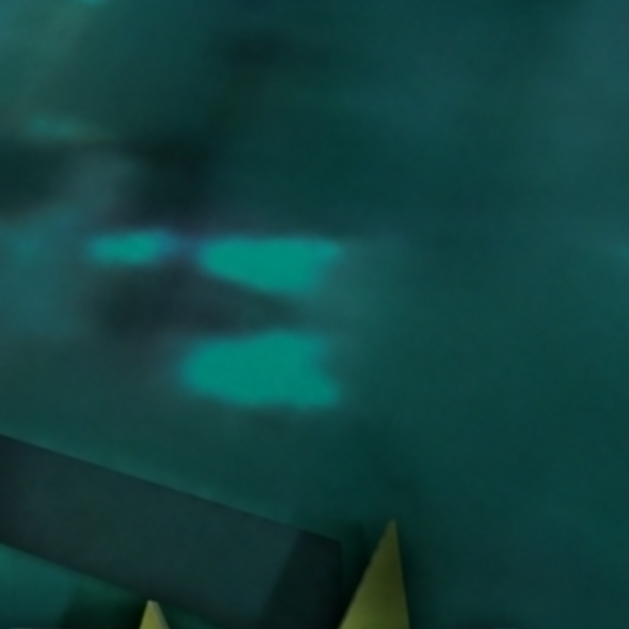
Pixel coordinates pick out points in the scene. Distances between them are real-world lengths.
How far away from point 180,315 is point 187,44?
0.111 meters

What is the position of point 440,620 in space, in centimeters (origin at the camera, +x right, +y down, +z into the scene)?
(3.0, 7.2, 16.5)

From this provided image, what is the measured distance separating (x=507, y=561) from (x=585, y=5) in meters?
0.211

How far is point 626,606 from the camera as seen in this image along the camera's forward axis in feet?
0.554

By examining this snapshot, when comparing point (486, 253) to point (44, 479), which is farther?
point (486, 253)

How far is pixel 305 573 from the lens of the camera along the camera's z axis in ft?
0.543

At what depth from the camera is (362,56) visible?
0.243 metres

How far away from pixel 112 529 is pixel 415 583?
0.075 meters

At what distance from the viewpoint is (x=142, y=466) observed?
0.176 meters

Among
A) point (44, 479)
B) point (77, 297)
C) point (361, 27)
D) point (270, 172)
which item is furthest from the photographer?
point (361, 27)

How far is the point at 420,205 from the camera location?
0.216 meters

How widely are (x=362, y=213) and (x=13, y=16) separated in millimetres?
156

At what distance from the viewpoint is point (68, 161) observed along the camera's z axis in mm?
216

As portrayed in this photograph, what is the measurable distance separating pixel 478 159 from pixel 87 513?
6.35 inches

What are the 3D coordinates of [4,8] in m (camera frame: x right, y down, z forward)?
(-0.119, -0.117, 0.245)

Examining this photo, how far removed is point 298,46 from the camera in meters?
0.244

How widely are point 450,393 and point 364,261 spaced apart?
0.047 metres

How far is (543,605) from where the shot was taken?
168 mm

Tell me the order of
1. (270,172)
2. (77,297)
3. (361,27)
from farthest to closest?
(361,27), (270,172), (77,297)

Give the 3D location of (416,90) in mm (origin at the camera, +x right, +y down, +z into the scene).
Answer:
(36, -80, 237)

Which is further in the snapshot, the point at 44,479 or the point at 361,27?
the point at 361,27

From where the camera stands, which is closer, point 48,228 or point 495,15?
point 48,228

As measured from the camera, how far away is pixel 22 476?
171mm
